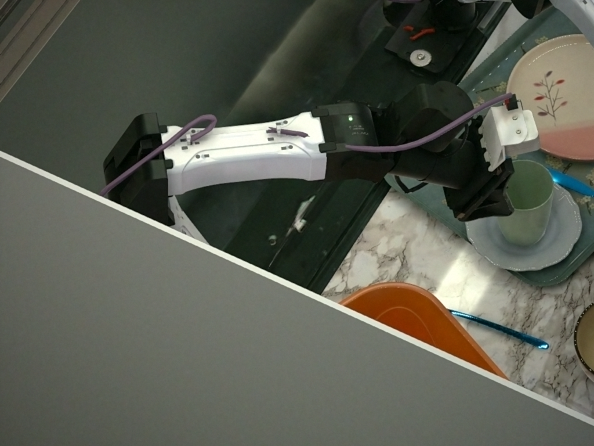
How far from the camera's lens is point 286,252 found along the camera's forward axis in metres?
2.848

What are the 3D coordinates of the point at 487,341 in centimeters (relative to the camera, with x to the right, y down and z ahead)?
(24.1, 14.9, 275.3)

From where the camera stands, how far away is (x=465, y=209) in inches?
99.24

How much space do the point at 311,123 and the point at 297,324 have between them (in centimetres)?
66.9

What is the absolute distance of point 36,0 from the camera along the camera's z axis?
3.119 meters

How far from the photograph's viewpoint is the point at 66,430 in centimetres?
227.6

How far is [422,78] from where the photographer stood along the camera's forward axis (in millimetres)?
2986

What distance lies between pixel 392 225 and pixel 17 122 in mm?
548

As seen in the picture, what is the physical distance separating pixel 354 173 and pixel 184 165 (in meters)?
0.194

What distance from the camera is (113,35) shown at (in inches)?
120.88

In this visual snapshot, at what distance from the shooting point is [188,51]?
119.83 inches

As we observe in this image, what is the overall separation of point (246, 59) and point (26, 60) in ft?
1.020

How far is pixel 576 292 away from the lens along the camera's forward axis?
2.782 m

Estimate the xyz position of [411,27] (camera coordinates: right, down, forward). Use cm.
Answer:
(15.9, -27.1, 301.5)

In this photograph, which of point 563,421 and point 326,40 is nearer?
point 563,421

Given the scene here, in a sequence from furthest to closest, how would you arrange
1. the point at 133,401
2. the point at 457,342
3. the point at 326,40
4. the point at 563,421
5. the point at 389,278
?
1. the point at 326,40
2. the point at 389,278
3. the point at 457,342
4. the point at 133,401
5. the point at 563,421

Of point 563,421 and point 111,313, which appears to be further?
point 111,313

